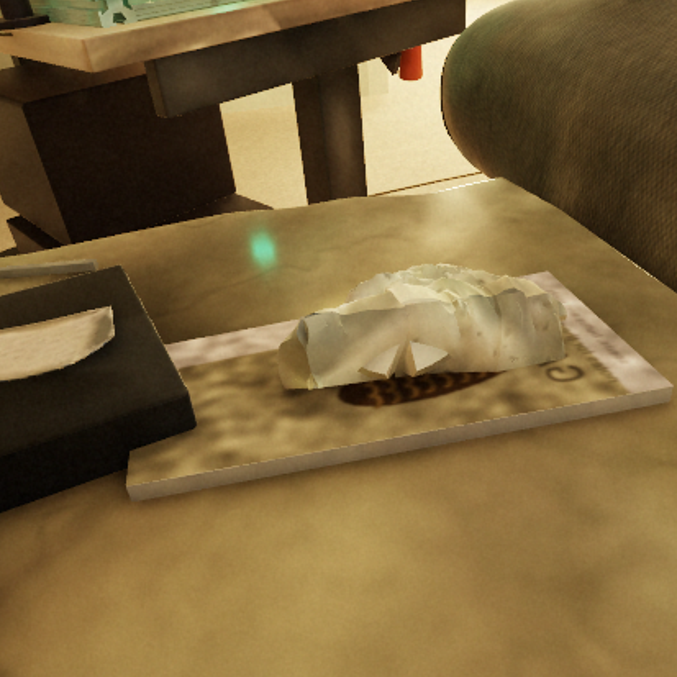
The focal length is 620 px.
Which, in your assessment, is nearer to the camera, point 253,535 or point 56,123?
point 253,535

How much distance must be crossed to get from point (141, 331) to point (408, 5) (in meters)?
0.67

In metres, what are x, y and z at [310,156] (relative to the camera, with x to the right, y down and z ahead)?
(-0.037, -0.243, 0.825)

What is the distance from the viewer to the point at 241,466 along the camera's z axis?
0.26m

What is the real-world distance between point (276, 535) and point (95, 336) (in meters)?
0.14

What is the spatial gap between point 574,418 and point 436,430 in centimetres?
6.5

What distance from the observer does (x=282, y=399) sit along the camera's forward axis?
291 millimetres

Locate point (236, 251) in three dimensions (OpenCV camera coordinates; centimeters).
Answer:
(-7.4, -6.4, 45.5)

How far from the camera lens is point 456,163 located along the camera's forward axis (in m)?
2.39

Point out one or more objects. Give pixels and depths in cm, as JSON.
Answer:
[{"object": "crumpled off-white sheet", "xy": [513, 335], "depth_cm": 28.4}]

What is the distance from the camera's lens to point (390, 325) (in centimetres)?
26.6

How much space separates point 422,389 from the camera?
11.39 inches

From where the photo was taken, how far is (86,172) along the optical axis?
121.5 centimetres

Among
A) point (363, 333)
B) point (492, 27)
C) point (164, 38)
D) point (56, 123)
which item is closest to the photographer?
point (363, 333)

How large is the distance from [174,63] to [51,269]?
0.936ft

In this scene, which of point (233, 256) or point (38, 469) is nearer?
point (38, 469)

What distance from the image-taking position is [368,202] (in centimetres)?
51.6

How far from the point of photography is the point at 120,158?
4.100 feet
